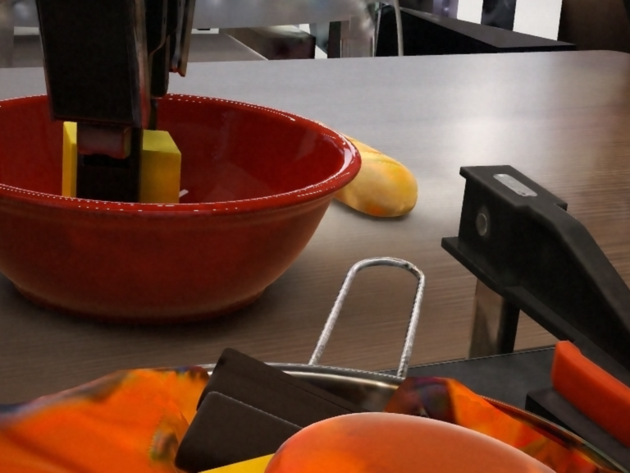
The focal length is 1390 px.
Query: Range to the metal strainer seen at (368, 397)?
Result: 30.2 cm.
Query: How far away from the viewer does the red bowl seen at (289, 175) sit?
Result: 55.5 cm.
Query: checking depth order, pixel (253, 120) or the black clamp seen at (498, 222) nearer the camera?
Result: The black clamp seen at (498, 222).
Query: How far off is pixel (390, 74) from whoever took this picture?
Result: 89.7 cm.
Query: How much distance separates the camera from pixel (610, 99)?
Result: 87.3 cm.
